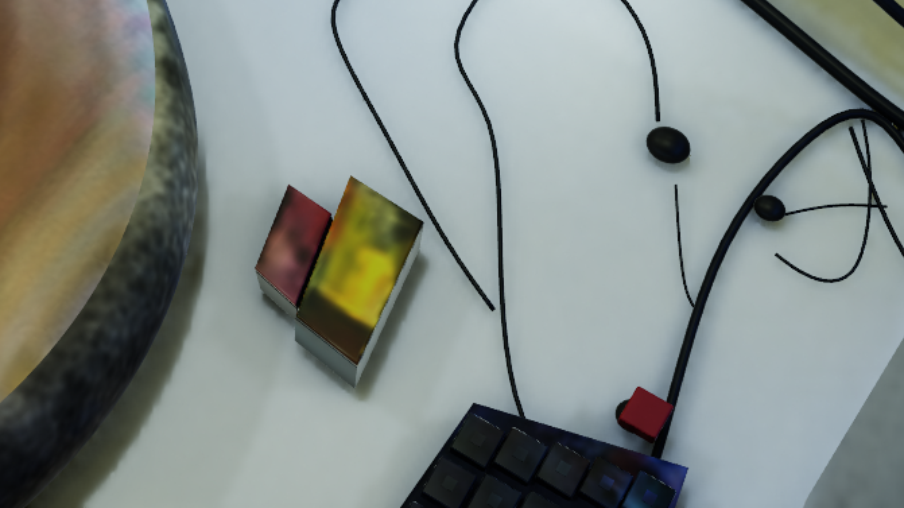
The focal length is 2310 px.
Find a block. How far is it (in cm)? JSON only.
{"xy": [361, 251], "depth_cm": 78.3}
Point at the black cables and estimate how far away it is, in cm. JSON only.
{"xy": [833, 65], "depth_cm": 85.9}
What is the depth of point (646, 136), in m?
0.845
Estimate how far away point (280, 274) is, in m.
0.784
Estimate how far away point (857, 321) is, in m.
0.817
